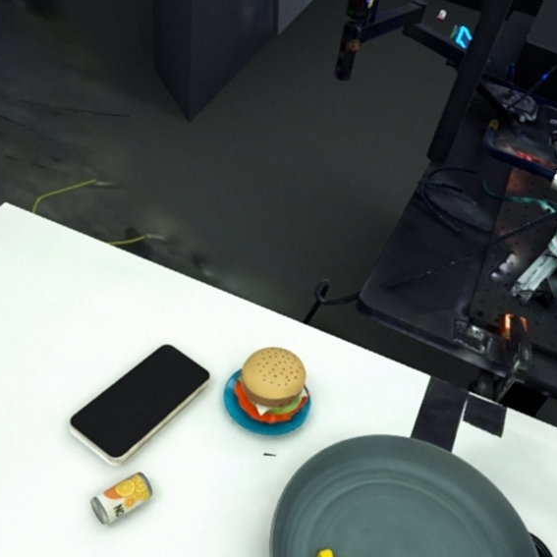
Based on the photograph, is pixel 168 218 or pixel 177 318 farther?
pixel 168 218

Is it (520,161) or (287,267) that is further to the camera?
(287,267)

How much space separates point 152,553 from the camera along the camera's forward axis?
2.005 ft

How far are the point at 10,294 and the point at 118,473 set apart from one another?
0.907ft

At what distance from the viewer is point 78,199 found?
209.5cm

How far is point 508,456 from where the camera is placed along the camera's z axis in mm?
754

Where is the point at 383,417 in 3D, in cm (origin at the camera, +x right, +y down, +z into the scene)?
(12.1, 16.1, 76.5)

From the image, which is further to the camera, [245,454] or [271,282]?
[271,282]

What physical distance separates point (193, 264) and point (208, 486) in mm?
1340

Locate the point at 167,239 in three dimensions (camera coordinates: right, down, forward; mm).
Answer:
(-333, -117, 2034)

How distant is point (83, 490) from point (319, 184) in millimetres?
1842

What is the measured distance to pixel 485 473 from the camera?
2.402 ft

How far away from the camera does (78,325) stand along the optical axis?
0.790 metres

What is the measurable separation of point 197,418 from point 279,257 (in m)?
1.355

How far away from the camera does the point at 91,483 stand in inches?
25.63

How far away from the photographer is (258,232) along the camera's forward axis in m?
2.129

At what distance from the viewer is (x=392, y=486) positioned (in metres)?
0.660
